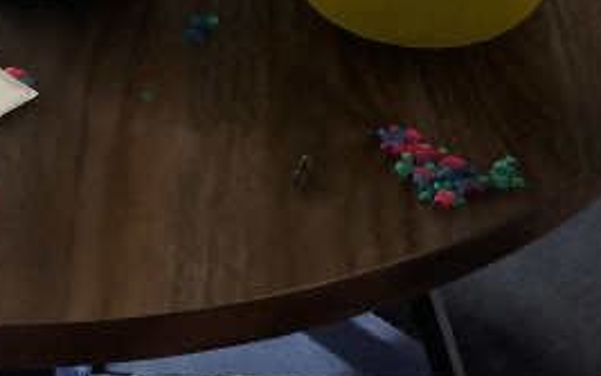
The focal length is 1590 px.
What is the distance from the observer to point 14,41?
30.60 inches

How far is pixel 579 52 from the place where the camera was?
0.797 m

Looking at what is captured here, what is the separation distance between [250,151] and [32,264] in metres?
0.122

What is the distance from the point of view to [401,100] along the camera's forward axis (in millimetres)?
755

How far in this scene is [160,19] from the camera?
2.630 ft

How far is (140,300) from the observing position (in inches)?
24.83

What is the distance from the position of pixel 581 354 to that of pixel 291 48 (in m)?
0.886

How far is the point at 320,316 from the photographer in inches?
25.85

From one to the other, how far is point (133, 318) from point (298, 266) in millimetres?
73

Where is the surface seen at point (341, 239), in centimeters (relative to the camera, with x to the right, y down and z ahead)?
(1.7, 2.2, 66.9)

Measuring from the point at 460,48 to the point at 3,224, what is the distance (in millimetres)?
257

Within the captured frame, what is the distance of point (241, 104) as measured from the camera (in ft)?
2.443

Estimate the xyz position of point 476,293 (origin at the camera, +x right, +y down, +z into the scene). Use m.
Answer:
(0.180, 0.108, 1.659)

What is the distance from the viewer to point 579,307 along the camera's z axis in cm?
162.7

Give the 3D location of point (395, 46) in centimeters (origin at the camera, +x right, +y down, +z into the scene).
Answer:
(4.7, -7.0, 79.3)

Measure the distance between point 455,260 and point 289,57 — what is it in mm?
154

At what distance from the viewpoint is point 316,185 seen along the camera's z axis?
69.8cm

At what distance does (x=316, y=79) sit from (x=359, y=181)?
0.081 metres
